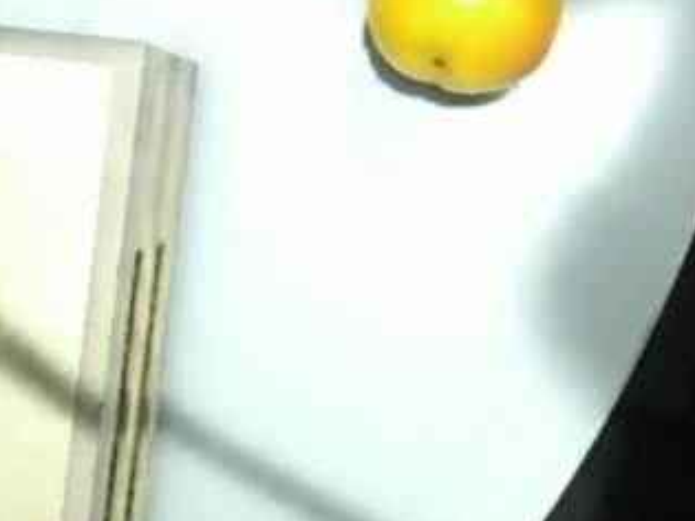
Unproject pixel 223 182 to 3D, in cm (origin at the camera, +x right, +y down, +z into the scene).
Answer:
(-4.4, -2.8, 30.6)

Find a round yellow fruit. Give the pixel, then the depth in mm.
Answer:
[444,3], 233 mm

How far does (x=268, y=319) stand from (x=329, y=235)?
0.037 metres

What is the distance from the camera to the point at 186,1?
0.300 m

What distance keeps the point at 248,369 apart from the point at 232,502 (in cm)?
4.8

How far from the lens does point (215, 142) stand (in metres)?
0.305

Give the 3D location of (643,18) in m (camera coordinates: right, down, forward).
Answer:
(0.098, -0.080, 0.279)

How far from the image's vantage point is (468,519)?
30.7cm

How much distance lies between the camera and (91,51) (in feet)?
0.829

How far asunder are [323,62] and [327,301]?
8.3 cm

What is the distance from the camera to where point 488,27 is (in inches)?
9.23

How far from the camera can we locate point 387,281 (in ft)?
0.990

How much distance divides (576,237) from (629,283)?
0.90 inches

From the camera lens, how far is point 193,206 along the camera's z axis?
1.012 ft

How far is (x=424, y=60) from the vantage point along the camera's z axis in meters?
0.249
